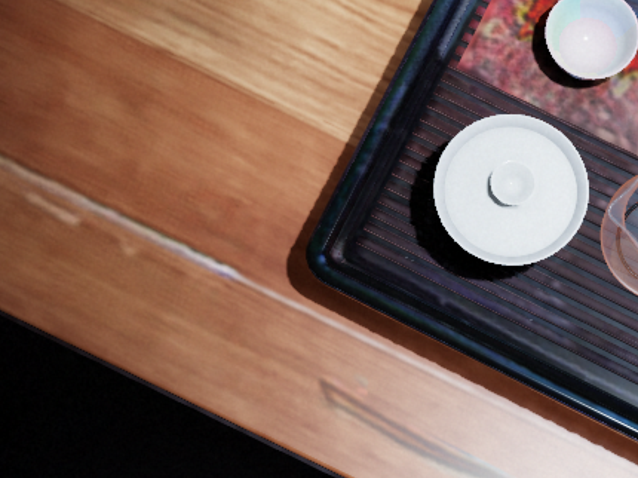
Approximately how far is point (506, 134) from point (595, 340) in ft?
0.449

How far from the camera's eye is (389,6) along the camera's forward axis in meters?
1.374

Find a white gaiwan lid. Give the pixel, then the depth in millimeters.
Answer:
(490, 202), 1236 millimeters

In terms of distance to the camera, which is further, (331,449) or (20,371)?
(20,371)

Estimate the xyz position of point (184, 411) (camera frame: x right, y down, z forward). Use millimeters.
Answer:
(-125, 160, 2007)

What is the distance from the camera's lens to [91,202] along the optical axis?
1.351 m

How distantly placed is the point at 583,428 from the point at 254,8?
0.336m

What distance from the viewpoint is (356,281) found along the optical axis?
4.210 feet

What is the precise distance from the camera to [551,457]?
1318 mm

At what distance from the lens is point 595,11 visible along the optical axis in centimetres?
130.9

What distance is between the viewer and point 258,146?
135.7cm

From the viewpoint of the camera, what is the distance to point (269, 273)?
4.400ft

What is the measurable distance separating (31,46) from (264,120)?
0.156m

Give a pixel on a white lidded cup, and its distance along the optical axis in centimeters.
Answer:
[561, 143], 125.2 centimeters

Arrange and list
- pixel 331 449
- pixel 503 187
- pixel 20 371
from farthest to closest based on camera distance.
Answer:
pixel 20 371 > pixel 331 449 > pixel 503 187

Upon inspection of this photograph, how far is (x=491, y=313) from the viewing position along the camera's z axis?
1.292 m

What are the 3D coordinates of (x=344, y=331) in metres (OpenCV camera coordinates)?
(0.016, 0.057, 1.334)

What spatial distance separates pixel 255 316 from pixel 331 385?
0.063m

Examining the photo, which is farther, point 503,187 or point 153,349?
point 153,349
